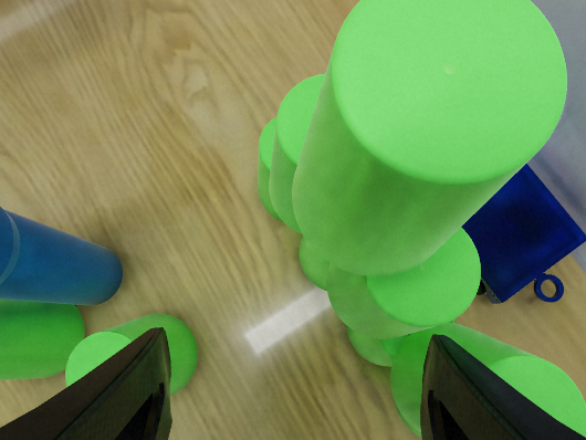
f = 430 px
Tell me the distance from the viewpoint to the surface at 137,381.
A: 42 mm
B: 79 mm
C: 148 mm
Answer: B
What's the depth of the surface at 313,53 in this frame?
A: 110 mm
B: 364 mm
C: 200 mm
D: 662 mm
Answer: B
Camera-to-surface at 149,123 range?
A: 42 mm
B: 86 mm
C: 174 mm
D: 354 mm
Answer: D
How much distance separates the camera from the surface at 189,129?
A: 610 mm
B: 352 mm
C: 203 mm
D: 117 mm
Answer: B
